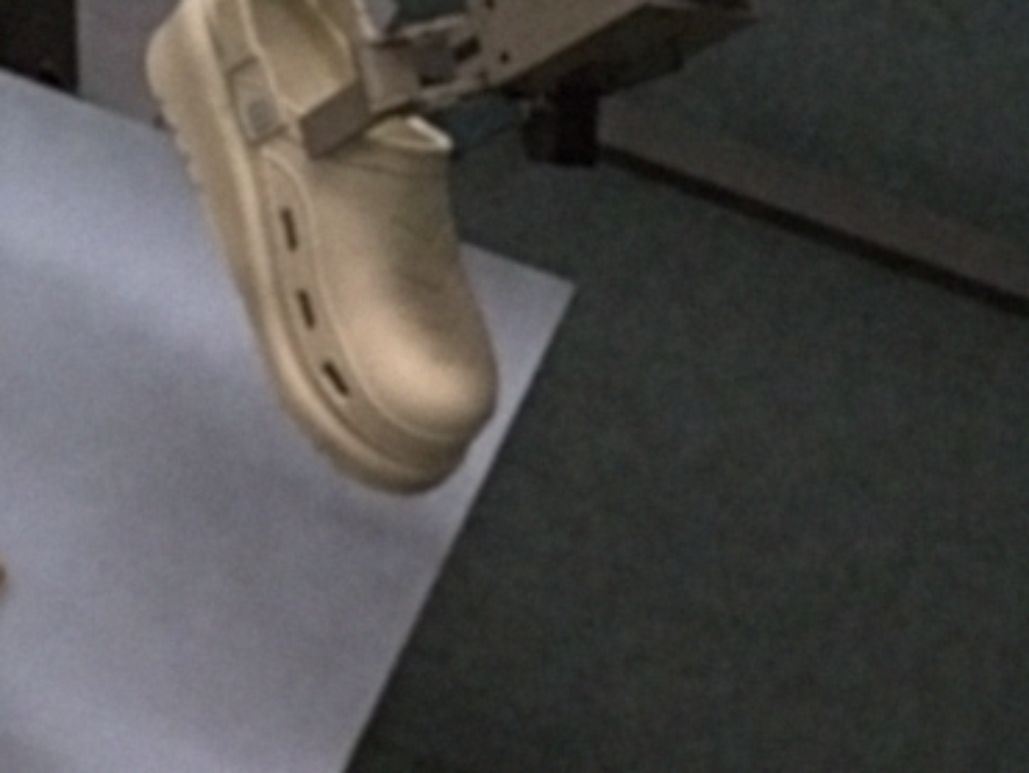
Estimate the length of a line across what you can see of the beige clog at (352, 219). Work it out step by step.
Physical span ≈ 10.3 cm
Edges: (228, 269), (444, 183)
Apparent span = √((444 − 228)² + (269 − 183)²) = 232 px
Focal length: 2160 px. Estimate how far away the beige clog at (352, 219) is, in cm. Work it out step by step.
Distance = focal length × physical span ÷ apparent span = 2160 × 10.3 ÷ 232 = 95.9 cm
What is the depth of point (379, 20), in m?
1.792
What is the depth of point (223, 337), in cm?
117.3
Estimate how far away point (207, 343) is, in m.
1.170
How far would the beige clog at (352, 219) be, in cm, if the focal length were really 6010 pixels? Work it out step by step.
Distance = focal length × physical span ÷ apparent span = 6010 × 10.3 ÷ 232 = 266.8 cm
